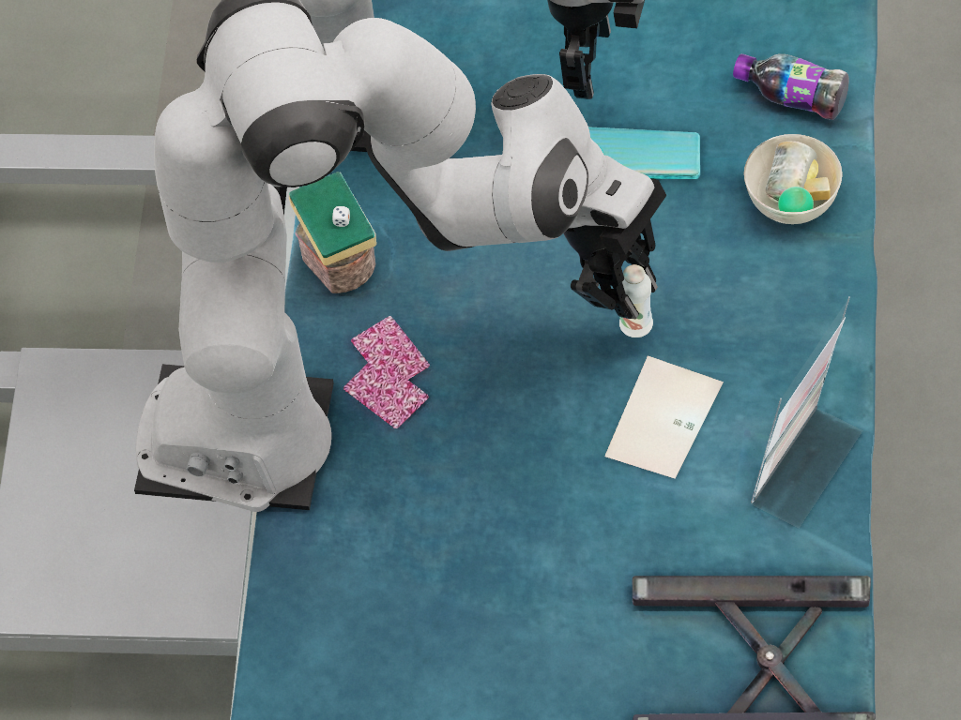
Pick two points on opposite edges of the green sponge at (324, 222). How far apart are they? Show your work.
True size ≈ 7.0 cm
Edges: (305, 233), (358, 204)
Apparent size = √((358 - 305)² + (233 - 204)²) = 60 px
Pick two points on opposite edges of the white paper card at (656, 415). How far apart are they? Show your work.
True size ≈ 8.9 cm
Edges: (626, 403), (697, 433)
Apparent size = √((697 - 626)² + (433 - 403)²) = 77 px
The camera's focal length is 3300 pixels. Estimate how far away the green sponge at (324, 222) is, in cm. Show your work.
Depth = focal length × true size / apparent size = 3300 × 7.0 / 60 = 385.0 cm
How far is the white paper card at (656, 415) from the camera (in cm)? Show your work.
Depth = focal length × true size / apparent size = 3300 × 8.9 / 77 = 381.4 cm
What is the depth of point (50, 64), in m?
5.02
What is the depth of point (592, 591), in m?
3.68
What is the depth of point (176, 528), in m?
4.37
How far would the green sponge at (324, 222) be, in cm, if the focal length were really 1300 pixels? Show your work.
Depth = focal length × true size / apparent size = 1300 × 7.0 / 60 = 151.7 cm
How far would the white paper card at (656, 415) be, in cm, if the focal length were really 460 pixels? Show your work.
Depth = focal length × true size / apparent size = 460 × 8.9 / 77 = 53.2 cm
